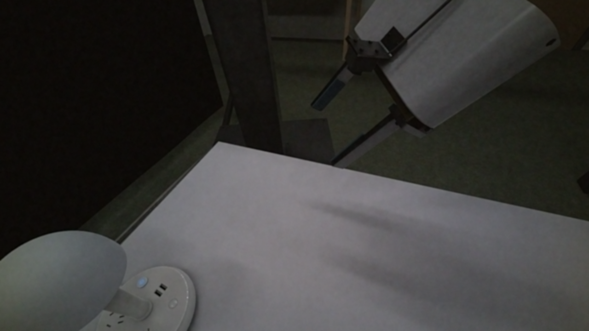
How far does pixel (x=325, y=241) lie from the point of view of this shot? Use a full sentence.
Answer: From the viewpoint of this photo, pixel (x=325, y=241) is 37.0 cm away.
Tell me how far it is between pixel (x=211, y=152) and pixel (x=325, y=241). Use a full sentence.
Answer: The 3D distance between pixel (x=211, y=152) and pixel (x=325, y=241) comes to 35.4 cm.
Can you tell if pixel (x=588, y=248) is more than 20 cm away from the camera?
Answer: yes
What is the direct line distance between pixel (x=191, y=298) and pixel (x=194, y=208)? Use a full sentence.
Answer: The distance from pixel (x=191, y=298) to pixel (x=194, y=208) is 17.6 cm.
